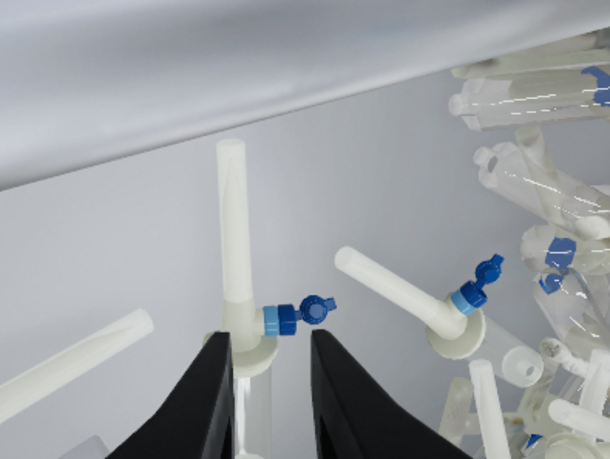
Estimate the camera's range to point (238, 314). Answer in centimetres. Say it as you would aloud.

Fourteen centimetres

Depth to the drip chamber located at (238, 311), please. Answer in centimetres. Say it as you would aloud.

Fourteen centimetres

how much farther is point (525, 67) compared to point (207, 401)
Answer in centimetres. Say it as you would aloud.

Eight centimetres

